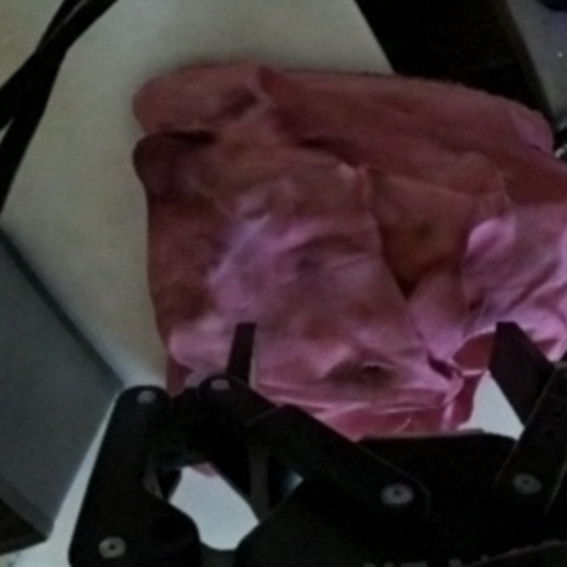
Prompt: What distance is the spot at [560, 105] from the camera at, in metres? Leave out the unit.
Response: 0.387

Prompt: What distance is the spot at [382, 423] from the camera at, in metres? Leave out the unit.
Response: 0.215

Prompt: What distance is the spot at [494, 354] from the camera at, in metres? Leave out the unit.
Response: 0.158

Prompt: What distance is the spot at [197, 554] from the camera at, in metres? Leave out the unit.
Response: 0.071

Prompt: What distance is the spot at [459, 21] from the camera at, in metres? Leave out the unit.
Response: 1.000

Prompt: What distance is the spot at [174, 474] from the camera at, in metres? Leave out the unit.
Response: 0.115

